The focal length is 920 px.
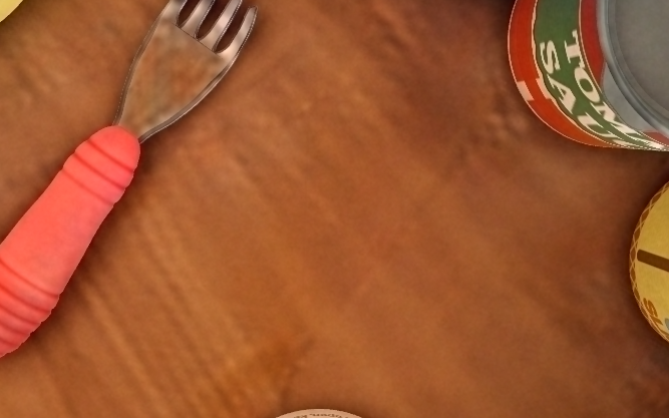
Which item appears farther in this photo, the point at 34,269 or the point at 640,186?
the point at 640,186

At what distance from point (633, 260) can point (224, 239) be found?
0.414 ft

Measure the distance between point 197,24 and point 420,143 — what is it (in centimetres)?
7.7

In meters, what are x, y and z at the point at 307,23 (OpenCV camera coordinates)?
(-0.008, -0.056, 0.279)

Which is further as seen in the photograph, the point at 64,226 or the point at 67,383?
the point at 67,383

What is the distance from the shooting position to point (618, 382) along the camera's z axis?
0.295 metres

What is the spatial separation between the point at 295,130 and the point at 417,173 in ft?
0.131

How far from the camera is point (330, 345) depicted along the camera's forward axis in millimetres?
288

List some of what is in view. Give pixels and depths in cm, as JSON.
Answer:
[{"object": "red handled fork", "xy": [19, 291], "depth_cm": 26.4}]

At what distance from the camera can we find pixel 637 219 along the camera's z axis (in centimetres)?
29.0

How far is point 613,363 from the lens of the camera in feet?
0.965

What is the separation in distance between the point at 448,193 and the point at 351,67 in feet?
0.161

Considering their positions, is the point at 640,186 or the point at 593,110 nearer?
the point at 593,110

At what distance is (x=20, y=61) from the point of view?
0.900ft

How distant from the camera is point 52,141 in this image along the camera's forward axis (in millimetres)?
277

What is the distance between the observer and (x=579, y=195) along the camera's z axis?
28.8cm

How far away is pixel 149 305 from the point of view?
0.283m

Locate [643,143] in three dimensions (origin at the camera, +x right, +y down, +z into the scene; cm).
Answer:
(7.7, -1.6, 23.2)
